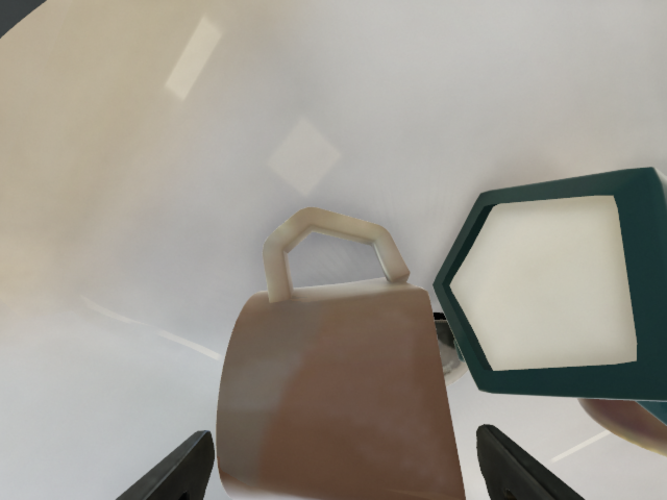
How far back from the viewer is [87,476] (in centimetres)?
8.9

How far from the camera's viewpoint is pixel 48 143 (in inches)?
3.21

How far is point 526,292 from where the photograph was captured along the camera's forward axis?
9.3 cm

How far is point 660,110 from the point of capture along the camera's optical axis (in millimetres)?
105

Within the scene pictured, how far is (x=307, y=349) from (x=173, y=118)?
0.10 m

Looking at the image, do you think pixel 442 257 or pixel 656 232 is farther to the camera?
pixel 442 257

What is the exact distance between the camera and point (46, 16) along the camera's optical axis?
63mm

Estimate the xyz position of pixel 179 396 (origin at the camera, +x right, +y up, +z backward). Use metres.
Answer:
(-0.083, -0.079, -0.125)

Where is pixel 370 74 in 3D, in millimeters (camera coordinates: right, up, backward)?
(15, 73, -96)

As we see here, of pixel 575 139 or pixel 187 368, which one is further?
pixel 187 368

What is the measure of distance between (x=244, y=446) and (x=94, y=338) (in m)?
0.10

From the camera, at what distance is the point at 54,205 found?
95mm

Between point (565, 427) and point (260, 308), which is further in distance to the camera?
point (565, 427)

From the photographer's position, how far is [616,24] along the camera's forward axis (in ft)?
0.30

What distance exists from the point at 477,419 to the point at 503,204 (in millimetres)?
204

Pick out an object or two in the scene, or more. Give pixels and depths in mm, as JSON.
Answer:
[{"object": "brown mug", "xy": [310, 375], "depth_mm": 72}]

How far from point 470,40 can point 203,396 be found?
21.6cm

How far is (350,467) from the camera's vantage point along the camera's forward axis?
0.213 feet
